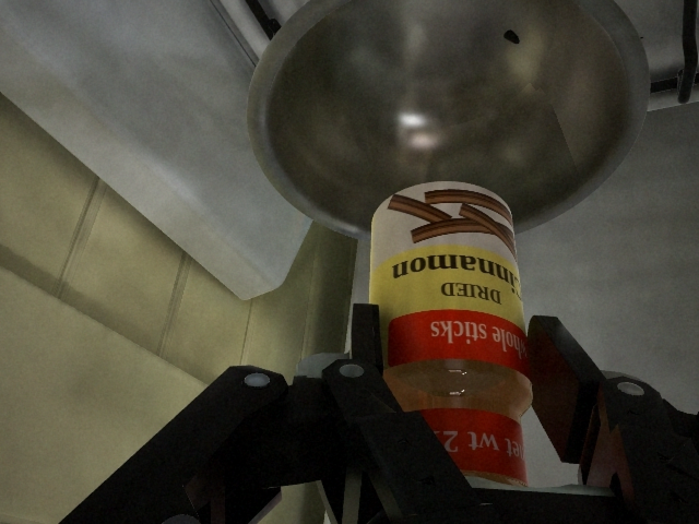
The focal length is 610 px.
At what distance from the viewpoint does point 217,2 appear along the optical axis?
0.360 m

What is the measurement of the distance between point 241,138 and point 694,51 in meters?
0.263

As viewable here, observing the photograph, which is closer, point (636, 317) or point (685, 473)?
point (685, 473)

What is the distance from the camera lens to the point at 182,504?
82 mm

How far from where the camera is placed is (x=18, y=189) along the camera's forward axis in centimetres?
31.3

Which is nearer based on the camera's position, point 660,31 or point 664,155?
point 660,31

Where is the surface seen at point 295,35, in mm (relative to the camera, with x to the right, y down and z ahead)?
(-21, -87, 232)

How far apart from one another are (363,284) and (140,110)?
0.754ft

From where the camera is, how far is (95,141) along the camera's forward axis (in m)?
0.318

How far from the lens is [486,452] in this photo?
0.458 feet

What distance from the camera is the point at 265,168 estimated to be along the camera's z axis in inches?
11.64

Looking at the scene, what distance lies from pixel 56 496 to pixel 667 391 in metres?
0.333

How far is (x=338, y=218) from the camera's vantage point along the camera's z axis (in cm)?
33.2

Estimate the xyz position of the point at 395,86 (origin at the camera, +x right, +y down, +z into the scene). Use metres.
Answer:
(0.027, -0.103, 0.357)

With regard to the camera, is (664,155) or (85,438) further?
(664,155)

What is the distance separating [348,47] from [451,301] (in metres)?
0.222

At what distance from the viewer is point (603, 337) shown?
386 millimetres

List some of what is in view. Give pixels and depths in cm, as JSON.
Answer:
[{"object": "stove", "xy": [688, 6], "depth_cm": 30.6}]
